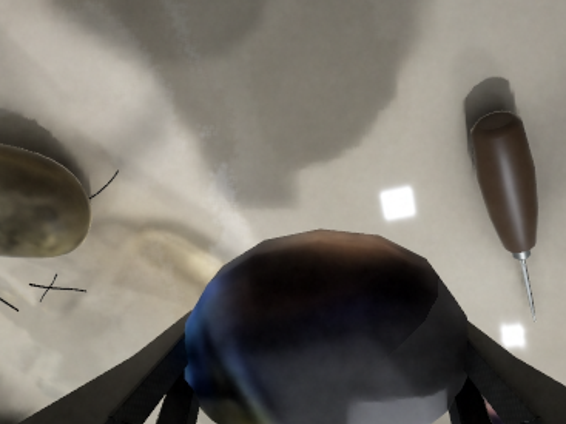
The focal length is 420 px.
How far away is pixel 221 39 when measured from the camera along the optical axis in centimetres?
17.2

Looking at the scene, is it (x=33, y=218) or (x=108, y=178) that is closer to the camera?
(x=33, y=218)

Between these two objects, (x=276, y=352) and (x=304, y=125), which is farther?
(x=304, y=125)

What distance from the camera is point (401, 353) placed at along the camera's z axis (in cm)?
10.1

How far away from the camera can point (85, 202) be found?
8.14 inches

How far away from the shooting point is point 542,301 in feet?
0.753

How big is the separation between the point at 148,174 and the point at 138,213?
0.025m

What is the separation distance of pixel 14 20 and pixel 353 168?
0.150m

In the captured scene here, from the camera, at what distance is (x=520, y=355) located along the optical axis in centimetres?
25.7

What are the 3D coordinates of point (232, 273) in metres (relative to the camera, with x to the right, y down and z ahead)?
(-0.013, 0.016, 0.109)

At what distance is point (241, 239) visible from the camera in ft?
0.745

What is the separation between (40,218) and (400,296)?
0.541 feet

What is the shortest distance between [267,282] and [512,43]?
5.44 inches

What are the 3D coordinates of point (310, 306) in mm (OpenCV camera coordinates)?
(7, 23, 98)

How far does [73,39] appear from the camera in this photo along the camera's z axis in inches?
7.06

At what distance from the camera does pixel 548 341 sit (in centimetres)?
24.7

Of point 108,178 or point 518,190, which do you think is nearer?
point 518,190
